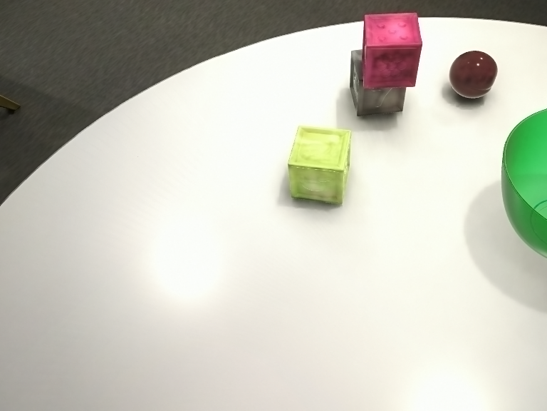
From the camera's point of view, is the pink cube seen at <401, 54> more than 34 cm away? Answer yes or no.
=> yes
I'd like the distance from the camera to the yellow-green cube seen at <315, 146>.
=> ~49.2 cm
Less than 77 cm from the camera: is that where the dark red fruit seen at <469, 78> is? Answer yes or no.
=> yes
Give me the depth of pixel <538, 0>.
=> ~192.5 cm
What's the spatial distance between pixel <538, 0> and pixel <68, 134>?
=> ~180.7 cm
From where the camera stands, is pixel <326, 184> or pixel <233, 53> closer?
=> pixel <326, 184>
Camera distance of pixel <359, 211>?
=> ~50.6 cm
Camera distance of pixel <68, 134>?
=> ~170.4 cm
